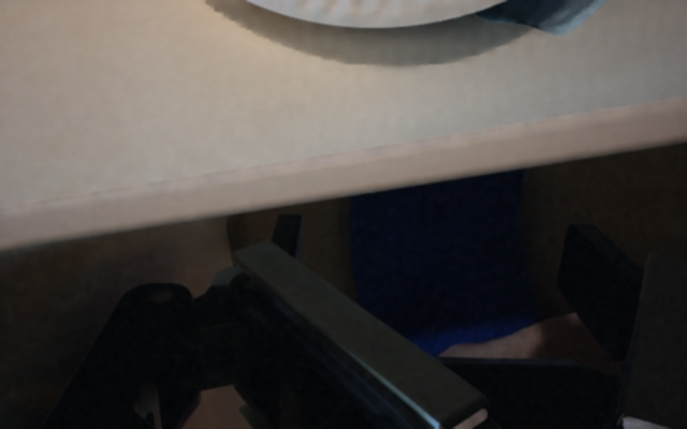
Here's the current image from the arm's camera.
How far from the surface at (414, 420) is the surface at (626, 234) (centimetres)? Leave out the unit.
18.2
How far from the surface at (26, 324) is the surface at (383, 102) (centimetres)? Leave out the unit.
15.8
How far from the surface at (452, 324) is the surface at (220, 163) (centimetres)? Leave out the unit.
11.0
